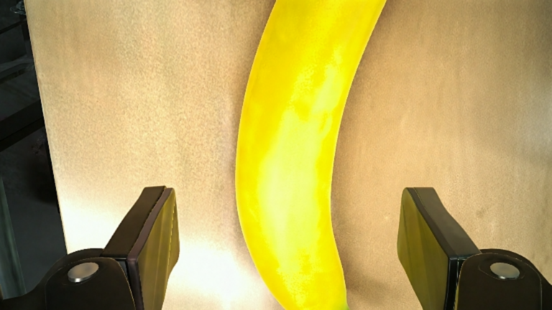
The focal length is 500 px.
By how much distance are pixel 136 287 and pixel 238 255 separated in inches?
4.71

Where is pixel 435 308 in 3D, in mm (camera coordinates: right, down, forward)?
(34, 33, 106)

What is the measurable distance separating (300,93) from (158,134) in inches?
2.77

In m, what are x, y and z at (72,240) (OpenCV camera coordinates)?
(-0.086, 0.037, 0.213)

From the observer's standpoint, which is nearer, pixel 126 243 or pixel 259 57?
pixel 126 243

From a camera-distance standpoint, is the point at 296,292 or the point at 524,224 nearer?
the point at 296,292

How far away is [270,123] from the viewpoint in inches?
6.21

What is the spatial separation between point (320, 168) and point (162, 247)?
0.214 ft

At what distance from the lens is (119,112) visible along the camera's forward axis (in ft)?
0.635

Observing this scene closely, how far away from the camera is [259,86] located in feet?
0.520

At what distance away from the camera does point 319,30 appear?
0.147m

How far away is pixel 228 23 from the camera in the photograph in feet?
0.598

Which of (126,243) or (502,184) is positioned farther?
(502,184)

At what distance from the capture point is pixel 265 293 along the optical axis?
0.731 ft

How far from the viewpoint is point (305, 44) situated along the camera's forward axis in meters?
0.149

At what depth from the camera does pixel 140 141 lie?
0.198m
